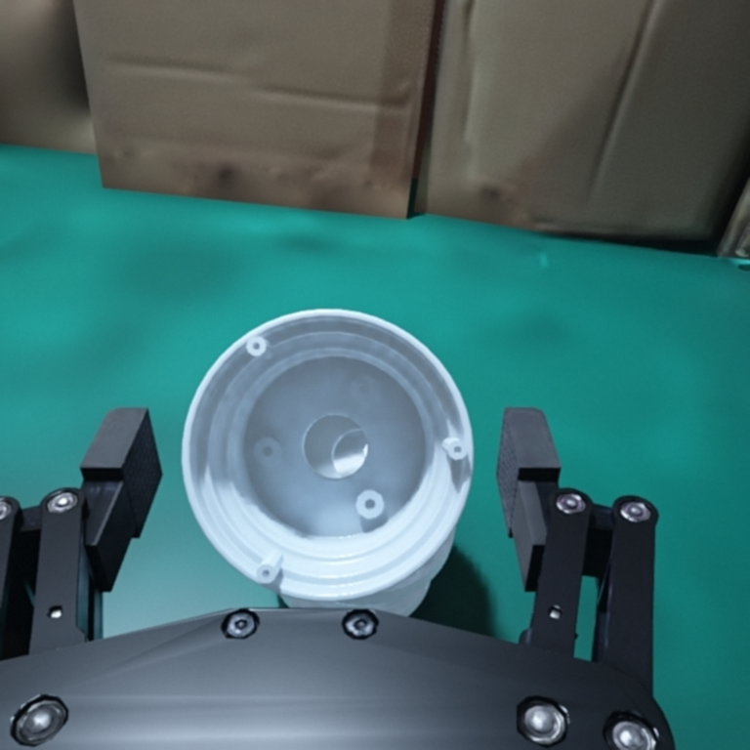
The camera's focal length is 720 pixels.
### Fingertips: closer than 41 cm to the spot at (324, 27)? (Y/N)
Y

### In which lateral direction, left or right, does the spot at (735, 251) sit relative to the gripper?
Should be right.

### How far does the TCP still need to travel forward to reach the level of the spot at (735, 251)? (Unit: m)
Around 0.265 m to go.

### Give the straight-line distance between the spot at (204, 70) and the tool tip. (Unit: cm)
29.3 cm in a straight line.

